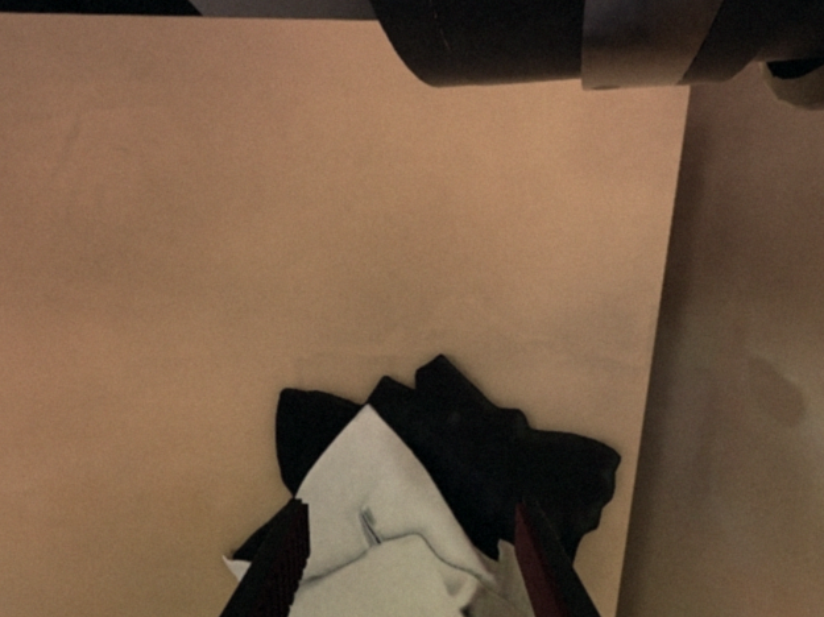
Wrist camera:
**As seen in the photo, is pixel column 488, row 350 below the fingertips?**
no

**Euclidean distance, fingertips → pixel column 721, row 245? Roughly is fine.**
about 44 cm

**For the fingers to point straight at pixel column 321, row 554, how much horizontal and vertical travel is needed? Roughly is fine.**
left: 7 cm, down: 11 cm

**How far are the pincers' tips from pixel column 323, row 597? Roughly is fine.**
about 15 cm

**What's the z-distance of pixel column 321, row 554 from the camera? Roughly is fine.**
about 23 cm

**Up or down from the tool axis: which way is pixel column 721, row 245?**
up

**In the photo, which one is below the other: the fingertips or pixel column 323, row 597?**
pixel column 323, row 597

